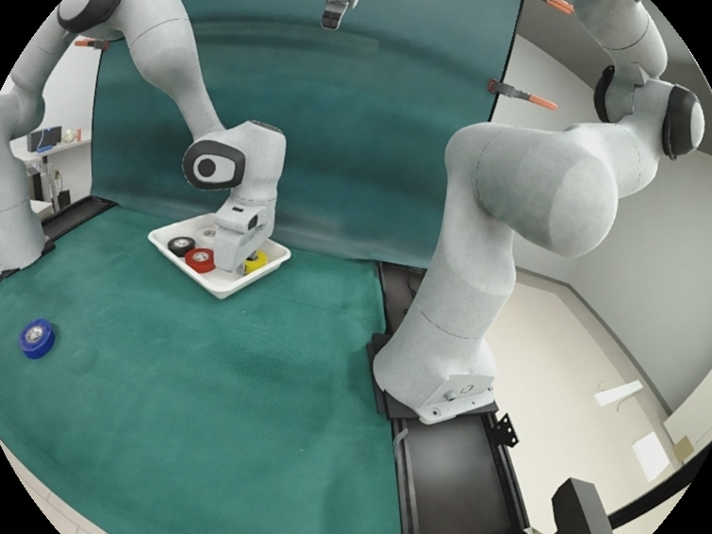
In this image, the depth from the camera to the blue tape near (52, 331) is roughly 24 cm.
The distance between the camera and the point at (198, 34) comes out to 44 cm.
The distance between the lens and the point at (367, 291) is 62 cm.
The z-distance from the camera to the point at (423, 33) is 47 cm.
